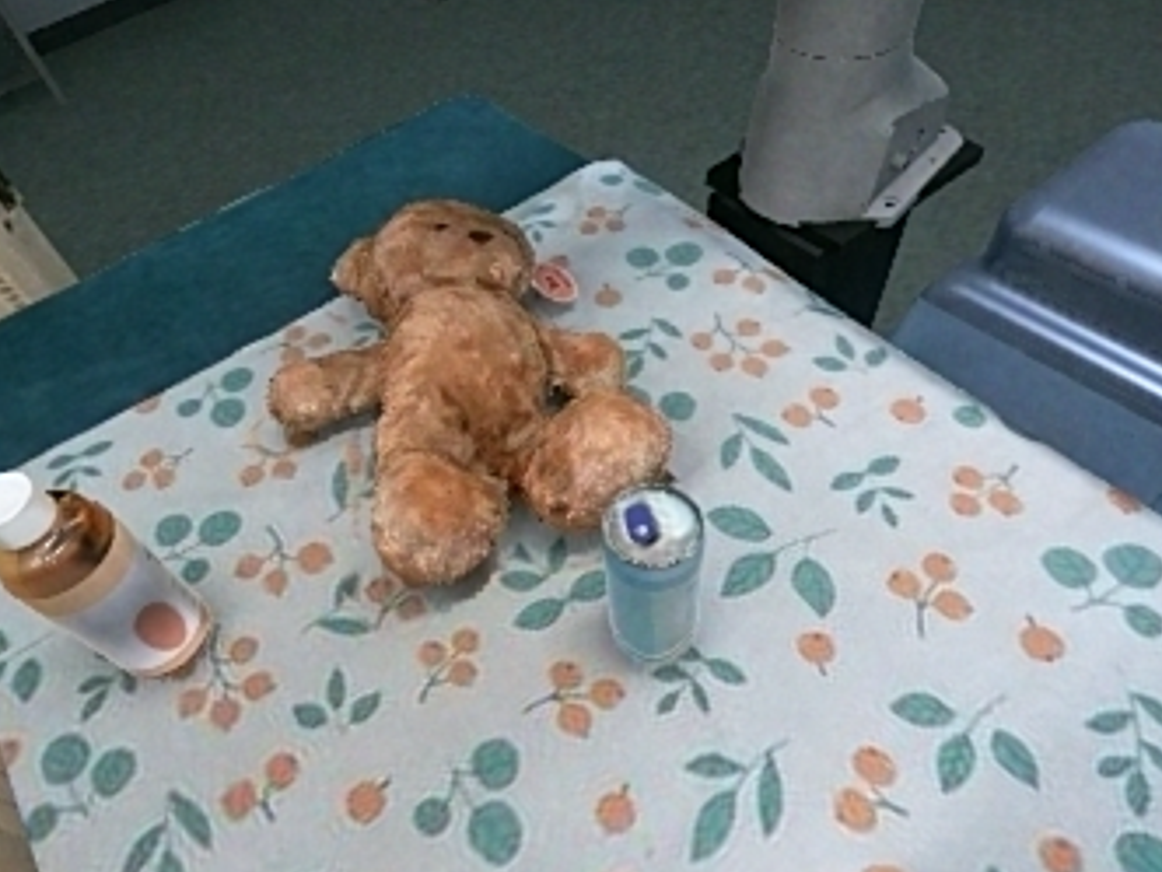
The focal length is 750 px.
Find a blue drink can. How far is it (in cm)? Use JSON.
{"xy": [652, 541], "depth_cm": 39.5}
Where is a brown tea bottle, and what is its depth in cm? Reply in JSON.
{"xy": [106, 586], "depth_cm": 43.9}
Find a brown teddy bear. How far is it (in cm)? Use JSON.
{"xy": [467, 400], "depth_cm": 54.3}
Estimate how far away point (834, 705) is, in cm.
46.2
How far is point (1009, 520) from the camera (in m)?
0.516
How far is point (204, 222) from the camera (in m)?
0.833
